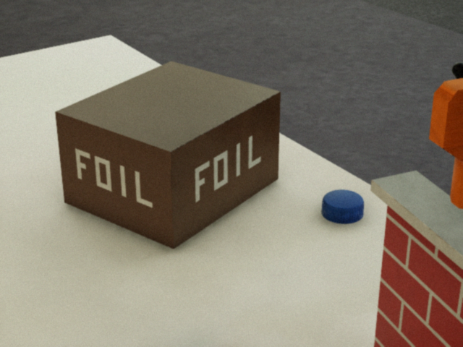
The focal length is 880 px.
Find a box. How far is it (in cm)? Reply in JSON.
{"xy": [146, 159], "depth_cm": 58.5}
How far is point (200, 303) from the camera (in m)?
0.550
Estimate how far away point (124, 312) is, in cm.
54.2
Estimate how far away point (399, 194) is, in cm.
36.5
